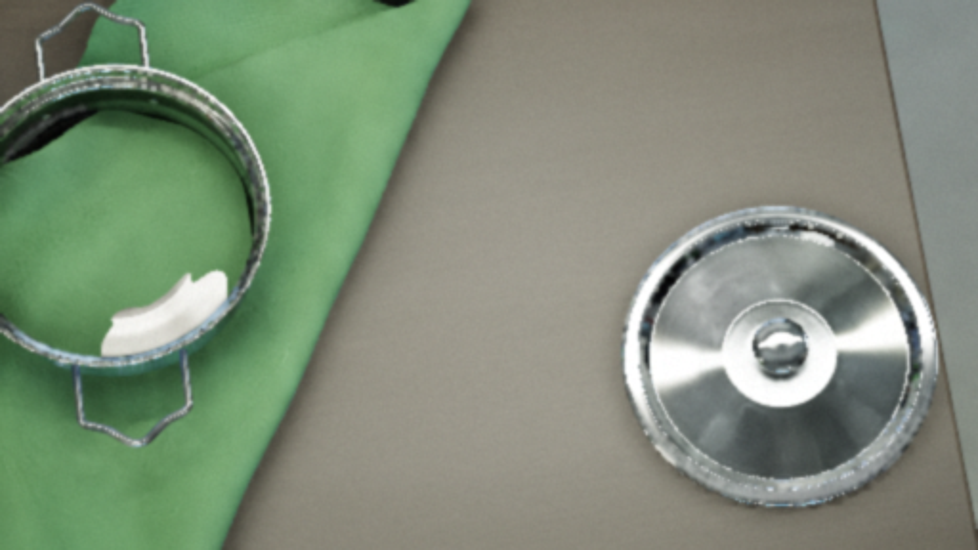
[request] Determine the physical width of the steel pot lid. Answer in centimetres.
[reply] 9.9 cm.
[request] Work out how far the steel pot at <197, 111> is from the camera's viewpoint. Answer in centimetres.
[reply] 119.4 cm.
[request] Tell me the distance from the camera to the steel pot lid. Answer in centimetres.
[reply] 118.4 cm.
